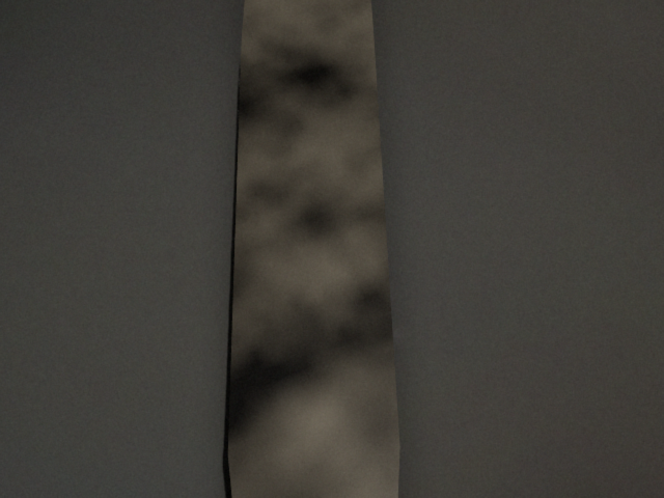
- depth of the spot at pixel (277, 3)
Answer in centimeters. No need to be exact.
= 13
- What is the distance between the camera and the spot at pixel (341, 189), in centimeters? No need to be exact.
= 11
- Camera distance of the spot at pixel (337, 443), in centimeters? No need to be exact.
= 9
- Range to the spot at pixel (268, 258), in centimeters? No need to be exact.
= 10
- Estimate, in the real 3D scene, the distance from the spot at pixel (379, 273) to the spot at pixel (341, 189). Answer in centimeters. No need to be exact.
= 2
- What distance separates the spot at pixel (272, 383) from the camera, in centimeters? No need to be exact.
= 9
